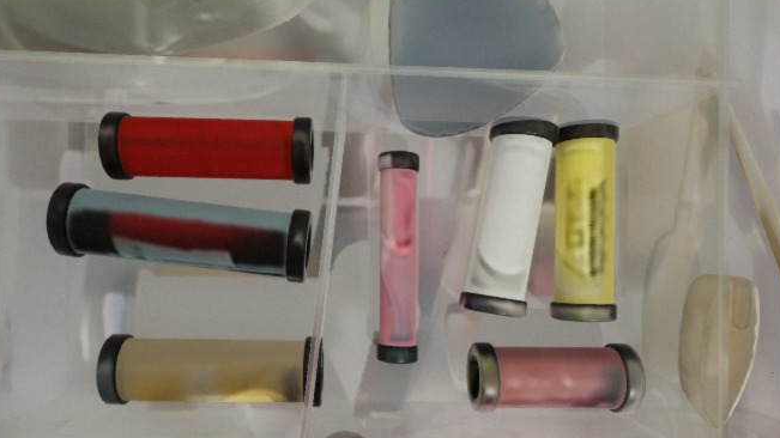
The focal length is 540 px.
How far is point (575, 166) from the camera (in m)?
0.147
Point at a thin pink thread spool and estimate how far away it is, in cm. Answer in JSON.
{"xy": [403, 232], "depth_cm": 15.0}
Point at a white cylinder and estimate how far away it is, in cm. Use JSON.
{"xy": [507, 260], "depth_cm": 14.4}
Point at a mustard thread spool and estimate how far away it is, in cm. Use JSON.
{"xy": [131, 381], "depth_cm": 14.2}
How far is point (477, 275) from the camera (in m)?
0.148
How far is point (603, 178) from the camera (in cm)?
14.5
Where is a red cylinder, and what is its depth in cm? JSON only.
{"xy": [193, 158], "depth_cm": 14.4}
